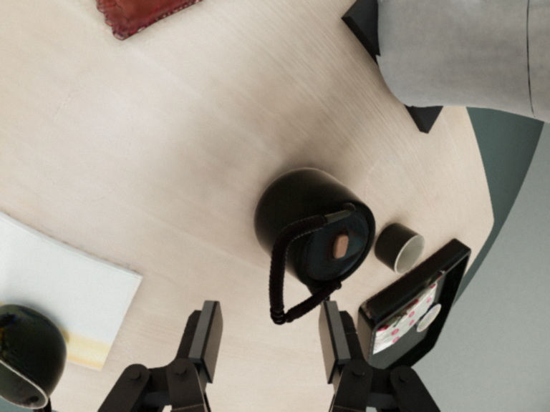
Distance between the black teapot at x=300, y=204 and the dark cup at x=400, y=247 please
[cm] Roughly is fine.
Just about 17 cm.

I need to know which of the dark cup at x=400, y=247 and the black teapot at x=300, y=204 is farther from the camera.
The dark cup is more distant.

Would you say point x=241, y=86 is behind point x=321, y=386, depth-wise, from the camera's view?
no

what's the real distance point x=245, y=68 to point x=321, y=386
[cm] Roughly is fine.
55 cm or so.

